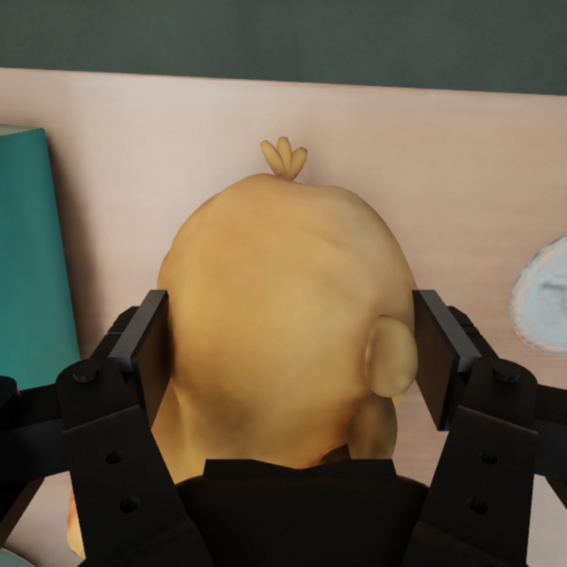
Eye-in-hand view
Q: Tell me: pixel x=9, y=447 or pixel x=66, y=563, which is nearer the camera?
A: pixel x=9, y=447
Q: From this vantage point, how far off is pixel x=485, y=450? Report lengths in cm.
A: 6.3
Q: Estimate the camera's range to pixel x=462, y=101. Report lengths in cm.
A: 18.4
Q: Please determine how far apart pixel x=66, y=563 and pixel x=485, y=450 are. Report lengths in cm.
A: 36.8
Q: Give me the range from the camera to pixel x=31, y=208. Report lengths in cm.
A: 18.2
